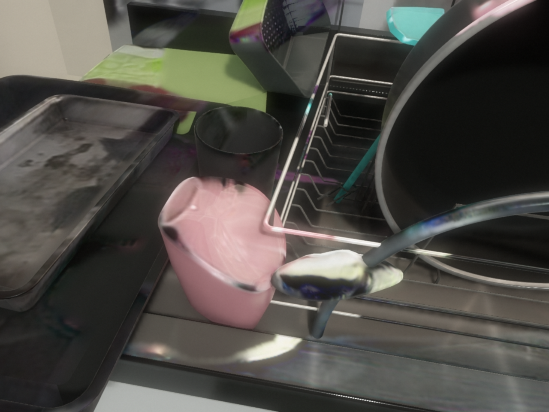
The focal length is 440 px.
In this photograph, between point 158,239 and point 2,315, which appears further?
point 158,239

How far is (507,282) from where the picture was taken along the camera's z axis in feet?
1.328

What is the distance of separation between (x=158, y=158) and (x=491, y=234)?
375 millimetres

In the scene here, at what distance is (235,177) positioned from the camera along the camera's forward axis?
1.204 ft

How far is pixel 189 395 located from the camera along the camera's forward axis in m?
0.385

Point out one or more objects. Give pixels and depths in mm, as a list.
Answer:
- dish rack [271, 219]: 323 mm
- perforated container [295, 61]: 627 mm

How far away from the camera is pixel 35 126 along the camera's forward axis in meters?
0.523

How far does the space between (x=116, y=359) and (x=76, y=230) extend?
136 millimetres

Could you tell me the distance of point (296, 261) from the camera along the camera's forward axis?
0.963 feet

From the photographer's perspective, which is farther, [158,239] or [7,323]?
[158,239]

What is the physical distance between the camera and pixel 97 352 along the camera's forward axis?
0.312 meters

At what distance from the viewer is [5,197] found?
0.436 meters

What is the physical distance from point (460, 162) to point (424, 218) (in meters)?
0.063

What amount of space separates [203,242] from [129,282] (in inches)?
4.16

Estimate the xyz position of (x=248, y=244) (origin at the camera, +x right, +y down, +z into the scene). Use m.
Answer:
(-0.019, 0.028, 0.315)

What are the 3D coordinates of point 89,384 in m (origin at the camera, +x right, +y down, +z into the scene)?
(-0.124, 0.119, 0.292)

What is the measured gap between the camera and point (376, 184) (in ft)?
1.139
